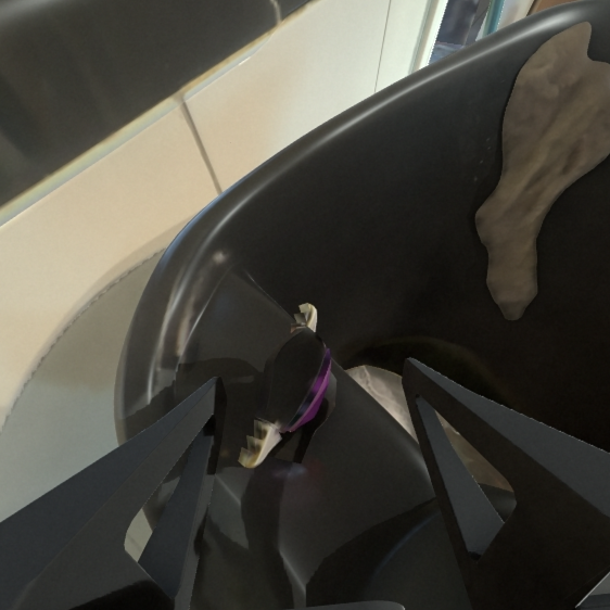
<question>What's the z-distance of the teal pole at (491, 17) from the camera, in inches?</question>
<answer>About 20.8 in</answer>
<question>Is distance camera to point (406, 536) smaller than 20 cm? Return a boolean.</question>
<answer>True</answer>
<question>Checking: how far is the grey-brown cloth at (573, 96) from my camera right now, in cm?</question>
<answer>About 24.4 cm</answer>
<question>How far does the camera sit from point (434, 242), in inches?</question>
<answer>About 12.7 in</answer>
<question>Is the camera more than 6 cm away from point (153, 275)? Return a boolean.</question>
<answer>True</answer>
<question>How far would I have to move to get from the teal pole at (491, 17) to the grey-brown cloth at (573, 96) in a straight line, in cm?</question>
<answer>About 47.8 cm</answer>
